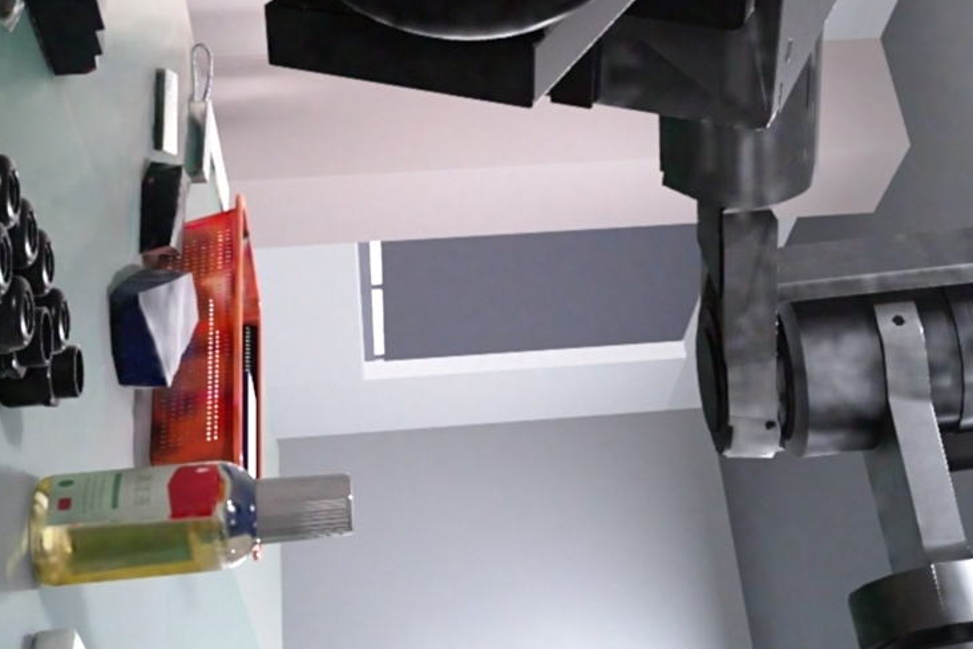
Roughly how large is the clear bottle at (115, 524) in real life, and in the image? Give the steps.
Physical span ≈ 14.2 cm
Endpoints: (30, 532), (256, 512)
Apparent span = √((256 - 30)² + (532 - 512)²) = 227 px
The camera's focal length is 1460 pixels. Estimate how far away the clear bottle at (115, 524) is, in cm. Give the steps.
Distance from the camera = focal length · physical span / apparent span = 1460 · 14.2 / 227 = 91.3 cm
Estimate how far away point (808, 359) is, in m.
0.506
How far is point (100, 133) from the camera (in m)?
1.289
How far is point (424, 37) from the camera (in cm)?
14.0
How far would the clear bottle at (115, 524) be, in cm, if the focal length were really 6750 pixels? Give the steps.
Distance from the camera = focal length · physical span / apparent span = 6750 · 14.2 / 227 = 422.2 cm
